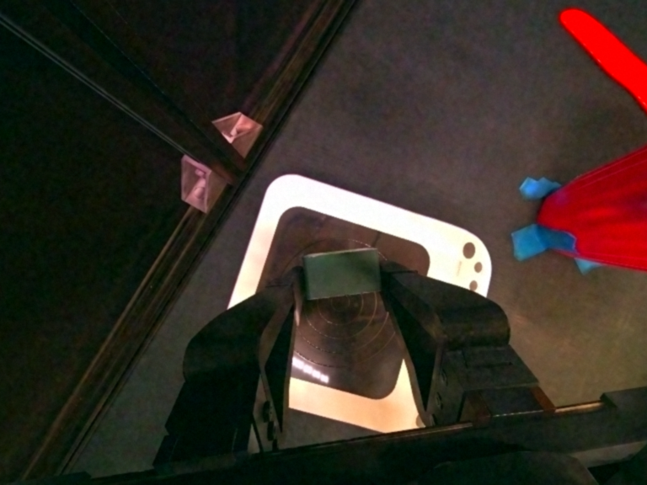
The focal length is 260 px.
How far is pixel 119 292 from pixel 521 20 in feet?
1.322

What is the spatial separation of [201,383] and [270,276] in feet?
0.370

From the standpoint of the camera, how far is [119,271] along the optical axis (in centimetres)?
18.0

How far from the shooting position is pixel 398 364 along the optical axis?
17.9cm

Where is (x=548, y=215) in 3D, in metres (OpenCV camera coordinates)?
(0.187, -0.022, 0.197)

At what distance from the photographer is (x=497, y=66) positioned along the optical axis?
8.65 inches

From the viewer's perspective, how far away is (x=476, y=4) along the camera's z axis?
0.222m

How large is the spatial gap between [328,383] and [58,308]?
15.9 centimetres

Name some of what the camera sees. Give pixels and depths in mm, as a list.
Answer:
- red toy knife (602, 51): 215 mm

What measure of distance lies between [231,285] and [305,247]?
76 mm

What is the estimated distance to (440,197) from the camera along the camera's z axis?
0.710ft

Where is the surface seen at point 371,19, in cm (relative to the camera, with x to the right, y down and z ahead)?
(4.5, -19.4, 22.4)

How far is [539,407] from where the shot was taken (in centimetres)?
5.5

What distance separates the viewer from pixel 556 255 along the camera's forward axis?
0.212 metres

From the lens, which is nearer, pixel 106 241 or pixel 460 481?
pixel 460 481

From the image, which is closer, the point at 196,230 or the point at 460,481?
the point at 460,481

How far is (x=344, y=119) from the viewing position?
0.221 m

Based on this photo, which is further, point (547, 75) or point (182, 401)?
point (547, 75)
